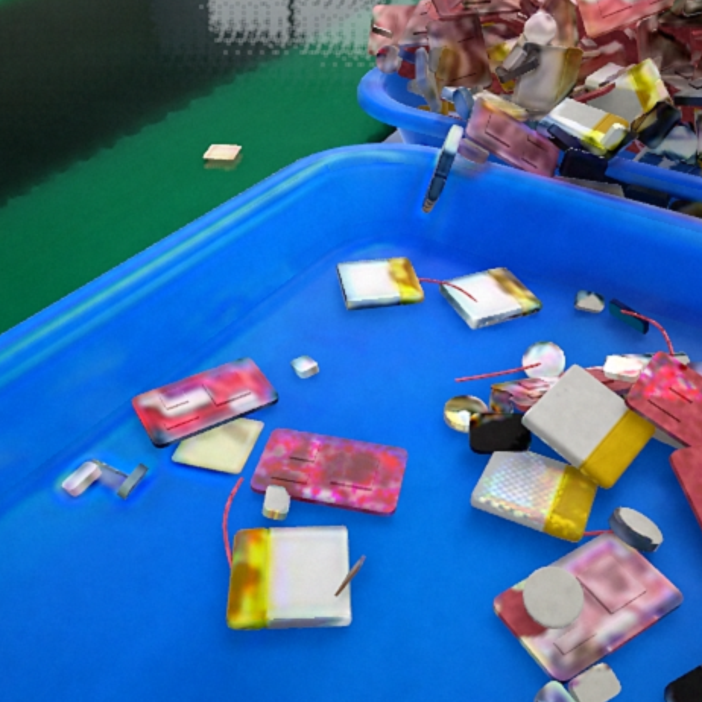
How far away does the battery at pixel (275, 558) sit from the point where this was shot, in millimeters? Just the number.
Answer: 127
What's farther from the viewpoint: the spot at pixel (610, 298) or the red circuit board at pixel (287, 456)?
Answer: spot at pixel (610, 298)
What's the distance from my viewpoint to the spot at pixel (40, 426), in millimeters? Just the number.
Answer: 148
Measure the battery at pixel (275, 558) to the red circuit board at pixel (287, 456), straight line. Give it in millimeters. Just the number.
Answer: 25
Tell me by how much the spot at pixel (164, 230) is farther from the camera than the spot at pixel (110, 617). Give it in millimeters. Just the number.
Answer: 117
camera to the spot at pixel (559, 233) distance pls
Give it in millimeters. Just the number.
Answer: 195
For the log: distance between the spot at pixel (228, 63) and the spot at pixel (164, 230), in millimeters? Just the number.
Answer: 159
